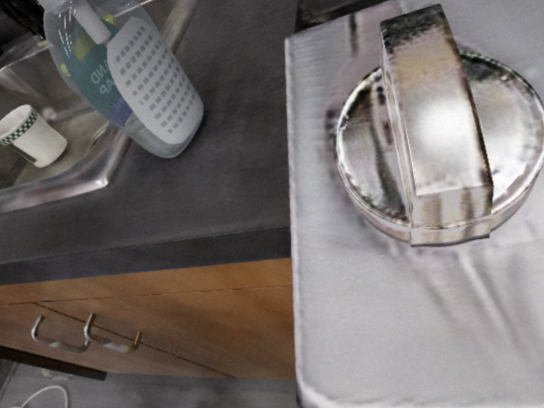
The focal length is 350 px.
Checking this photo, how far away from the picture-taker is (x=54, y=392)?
1.298 meters

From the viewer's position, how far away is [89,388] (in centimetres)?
124.3

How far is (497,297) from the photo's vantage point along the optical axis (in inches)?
3.33

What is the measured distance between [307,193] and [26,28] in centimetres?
54.1

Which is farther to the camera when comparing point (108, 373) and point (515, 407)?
point (108, 373)

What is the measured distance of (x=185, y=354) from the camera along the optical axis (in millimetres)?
704

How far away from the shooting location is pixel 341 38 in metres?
0.128

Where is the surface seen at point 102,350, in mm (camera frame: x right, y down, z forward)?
(-367, 319, 759)

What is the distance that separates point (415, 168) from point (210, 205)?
0.175 metres

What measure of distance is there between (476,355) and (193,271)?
28.1 cm

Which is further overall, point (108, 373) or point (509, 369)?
point (108, 373)

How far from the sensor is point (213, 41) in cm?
37.1

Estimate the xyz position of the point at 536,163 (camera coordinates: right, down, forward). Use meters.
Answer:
(0.058, -0.009, 0.074)

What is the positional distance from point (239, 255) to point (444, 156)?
0.181 meters

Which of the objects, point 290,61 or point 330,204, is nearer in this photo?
point 330,204

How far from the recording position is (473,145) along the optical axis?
6.2 centimetres

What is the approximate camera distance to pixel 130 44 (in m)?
0.224
